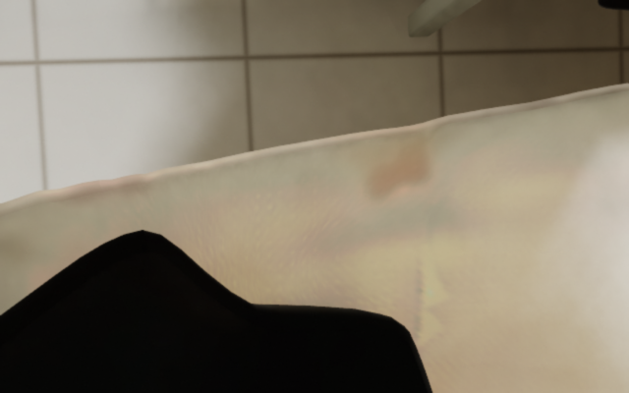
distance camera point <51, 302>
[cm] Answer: It's roughly 8.3 centimeters from the lens.
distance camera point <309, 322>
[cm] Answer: It's roughly 8.5 centimeters from the lens.
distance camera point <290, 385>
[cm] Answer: It's roughly 8.3 centimeters from the lens.
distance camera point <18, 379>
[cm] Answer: It's roughly 7.8 centimeters from the lens.
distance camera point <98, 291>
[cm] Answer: It's roughly 8.4 centimeters from the lens.
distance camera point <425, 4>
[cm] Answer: It's roughly 94.9 centimeters from the lens.
